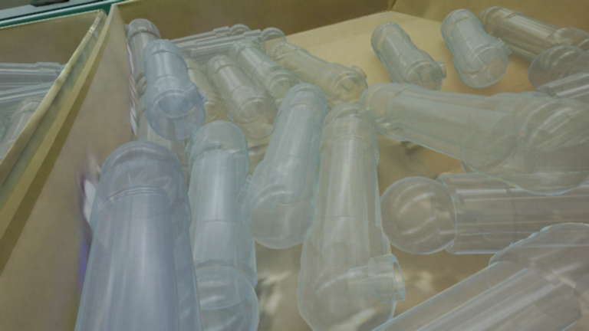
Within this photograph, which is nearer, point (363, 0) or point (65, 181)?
point (65, 181)

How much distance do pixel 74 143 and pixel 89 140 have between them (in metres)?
0.01

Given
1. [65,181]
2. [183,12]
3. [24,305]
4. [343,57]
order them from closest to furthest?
[24,305]
[65,181]
[343,57]
[183,12]

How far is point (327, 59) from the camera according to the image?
23.5 cm

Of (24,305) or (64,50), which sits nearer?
(24,305)

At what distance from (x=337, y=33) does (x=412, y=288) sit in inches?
10.09

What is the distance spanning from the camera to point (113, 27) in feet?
0.60

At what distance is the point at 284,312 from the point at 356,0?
0.32m

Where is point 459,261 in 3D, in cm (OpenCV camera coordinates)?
(4.9, 2.9, 9.0)

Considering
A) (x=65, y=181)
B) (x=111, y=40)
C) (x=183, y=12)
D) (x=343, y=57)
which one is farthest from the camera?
(x=183, y=12)

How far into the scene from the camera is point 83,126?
0.09 meters

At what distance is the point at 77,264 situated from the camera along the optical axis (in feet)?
0.20

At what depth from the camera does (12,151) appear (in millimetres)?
71

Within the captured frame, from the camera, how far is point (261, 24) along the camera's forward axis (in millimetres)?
287

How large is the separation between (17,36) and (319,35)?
0.792 ft

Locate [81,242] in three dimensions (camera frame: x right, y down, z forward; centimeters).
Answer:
(-4.7, 1.7, 6.6)

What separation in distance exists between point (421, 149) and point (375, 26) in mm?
199

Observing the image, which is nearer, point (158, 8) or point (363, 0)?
point (158, 8)

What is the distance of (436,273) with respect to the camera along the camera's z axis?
0.09 meters

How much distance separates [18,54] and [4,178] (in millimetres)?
243

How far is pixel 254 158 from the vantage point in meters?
0.14

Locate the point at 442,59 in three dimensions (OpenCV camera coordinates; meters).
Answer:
(0.102, -0.073, 0.207)

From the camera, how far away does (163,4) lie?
25.0 centimetres
